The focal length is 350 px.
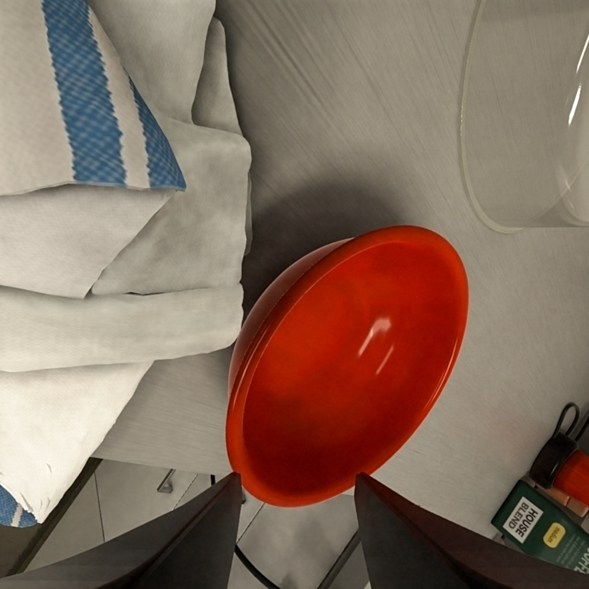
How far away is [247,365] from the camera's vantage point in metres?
0.135

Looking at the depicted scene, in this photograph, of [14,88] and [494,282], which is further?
[494,282]

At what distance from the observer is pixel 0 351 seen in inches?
3.81

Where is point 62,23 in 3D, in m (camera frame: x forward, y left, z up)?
(0.074, 0.049, 0.058)

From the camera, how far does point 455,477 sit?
506mm

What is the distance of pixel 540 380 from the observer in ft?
1.857

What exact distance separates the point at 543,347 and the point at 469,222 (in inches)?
13.42

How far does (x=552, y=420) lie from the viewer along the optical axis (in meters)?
0.711

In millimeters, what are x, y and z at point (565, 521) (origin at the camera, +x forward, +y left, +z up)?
(668, -520, -435)

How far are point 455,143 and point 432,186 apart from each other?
0.109 ft

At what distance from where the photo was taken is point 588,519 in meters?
0.812

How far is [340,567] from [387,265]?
526mm

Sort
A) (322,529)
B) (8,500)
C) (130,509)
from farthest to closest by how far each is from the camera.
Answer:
(130,509) → (322,529) → (8,500)

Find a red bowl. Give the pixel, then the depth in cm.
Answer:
(337, 311), 23.4 cm

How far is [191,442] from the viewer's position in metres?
0.212

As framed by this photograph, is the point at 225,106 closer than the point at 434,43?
Yes

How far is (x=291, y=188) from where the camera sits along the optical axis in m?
0.187

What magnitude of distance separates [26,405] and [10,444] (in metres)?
0.015
